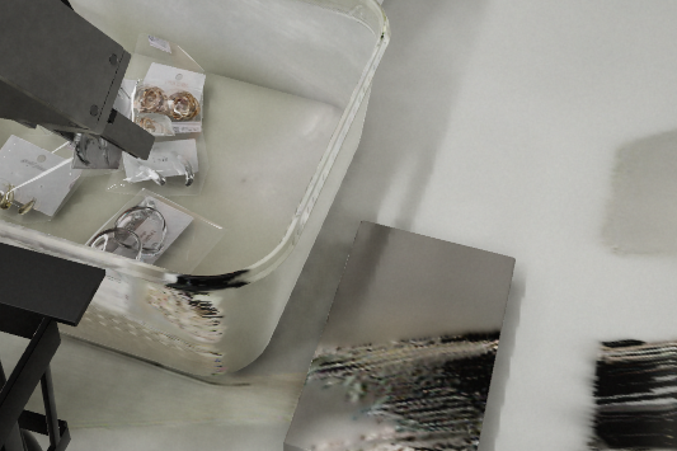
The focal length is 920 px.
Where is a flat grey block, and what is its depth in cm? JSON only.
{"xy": [405, 334], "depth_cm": 56.9}
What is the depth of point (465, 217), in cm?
66.4
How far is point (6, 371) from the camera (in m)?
0.56
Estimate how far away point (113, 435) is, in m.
0.54
